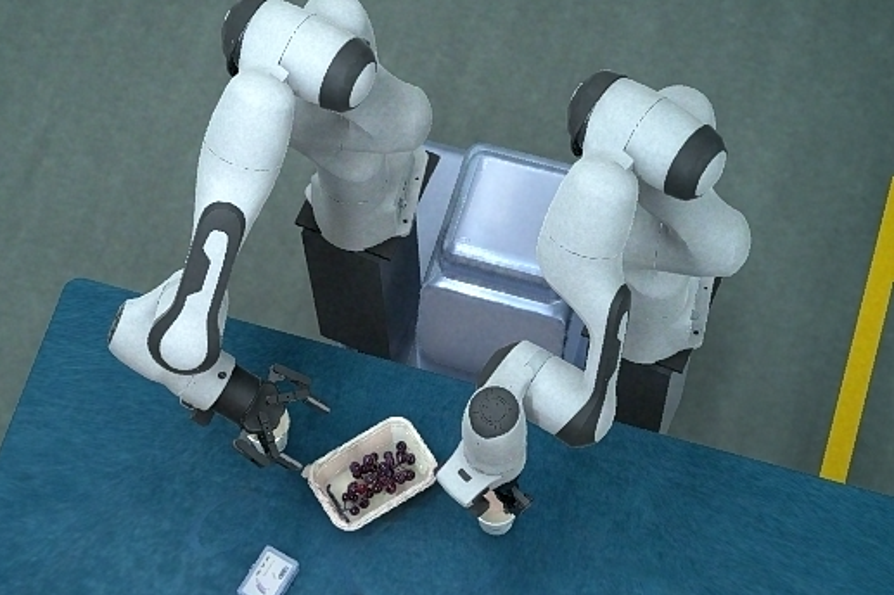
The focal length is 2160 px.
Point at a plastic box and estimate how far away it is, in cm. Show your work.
Pixel: (272, 580)
Edges: (250, 568), (286, 591)
Apparent span = √((286 - 250)² + (591 - 568)²) = 43 px
Physical span ≈ 6.5 cm
Depth = focal length · physical span / apparent span = 2160 · 6.5 / 43 = 326.5 cm
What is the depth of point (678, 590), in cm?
323.8
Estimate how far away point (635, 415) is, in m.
3.591
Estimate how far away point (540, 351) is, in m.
2.956
